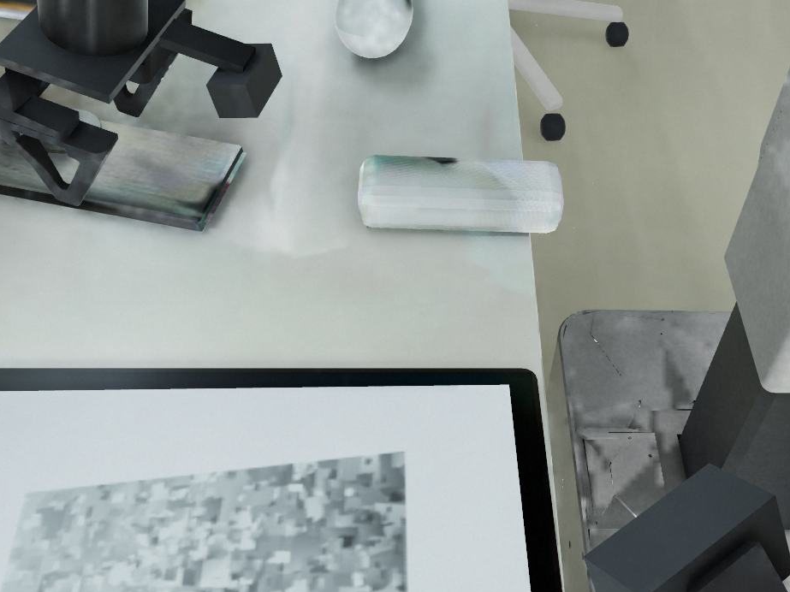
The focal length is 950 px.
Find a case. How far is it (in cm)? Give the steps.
Position in the image: (485, 209)
Edges: (358, 190), (563, 198)
Size in the image = √((563 - 358)² + (198 - 190)²) = 205 px
Actual size ≈ 12.7 cm
Distance = focal length · actual size / size in the image = 950 · 12.7 / 205 = 58.9 cm
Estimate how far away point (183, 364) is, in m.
0.527
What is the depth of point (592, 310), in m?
1.214
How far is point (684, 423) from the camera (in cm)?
111.2
